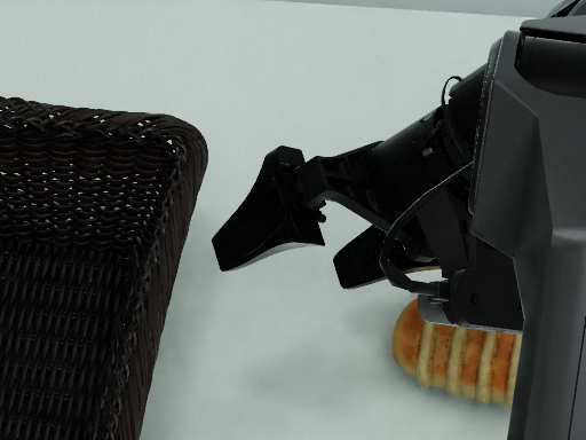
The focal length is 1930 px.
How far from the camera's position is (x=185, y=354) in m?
1.16

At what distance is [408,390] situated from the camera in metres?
1.14

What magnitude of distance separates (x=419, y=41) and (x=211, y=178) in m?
0.18

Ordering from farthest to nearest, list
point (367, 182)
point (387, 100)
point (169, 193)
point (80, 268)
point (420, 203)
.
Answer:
point (387, 100)
point (80, 268)
point (169, 193)
point (367, 182)
point (420, 203)

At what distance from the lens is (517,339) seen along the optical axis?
1.11m

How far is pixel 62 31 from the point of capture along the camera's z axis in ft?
4.38

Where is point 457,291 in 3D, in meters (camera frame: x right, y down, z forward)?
(0.082, 0.036, 0.964)

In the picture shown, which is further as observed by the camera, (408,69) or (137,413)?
(408,69)

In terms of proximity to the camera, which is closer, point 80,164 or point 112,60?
point 80,164

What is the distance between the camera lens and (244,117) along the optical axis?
1.28 m

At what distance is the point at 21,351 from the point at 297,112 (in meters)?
0.26

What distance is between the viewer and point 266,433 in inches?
44.11

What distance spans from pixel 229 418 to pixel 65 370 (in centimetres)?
10.1

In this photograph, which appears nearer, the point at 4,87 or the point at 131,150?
the point at 131,150

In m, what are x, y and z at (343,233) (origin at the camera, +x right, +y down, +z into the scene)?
(0.032, 0.008, 1.216)

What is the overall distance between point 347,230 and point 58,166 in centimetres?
18.7

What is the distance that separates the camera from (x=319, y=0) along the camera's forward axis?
136.7 centimetres

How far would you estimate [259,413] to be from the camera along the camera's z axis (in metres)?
1.13

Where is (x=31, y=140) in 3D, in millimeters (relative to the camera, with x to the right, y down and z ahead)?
(-157, -48, 1158)

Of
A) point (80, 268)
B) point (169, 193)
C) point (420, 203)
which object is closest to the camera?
point (420, 203)

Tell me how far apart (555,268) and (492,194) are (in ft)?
0.16

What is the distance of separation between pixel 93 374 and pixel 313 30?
0.32 metres

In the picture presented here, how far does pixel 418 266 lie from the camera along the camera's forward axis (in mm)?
1091
